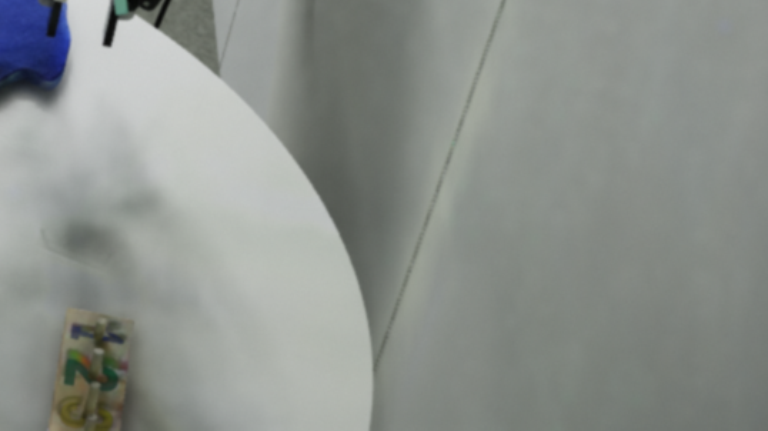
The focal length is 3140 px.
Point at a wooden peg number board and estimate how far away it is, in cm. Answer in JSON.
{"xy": [93, 338], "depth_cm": 223.8}
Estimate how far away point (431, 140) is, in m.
3.11
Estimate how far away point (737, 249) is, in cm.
224.1
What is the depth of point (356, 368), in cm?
229.7
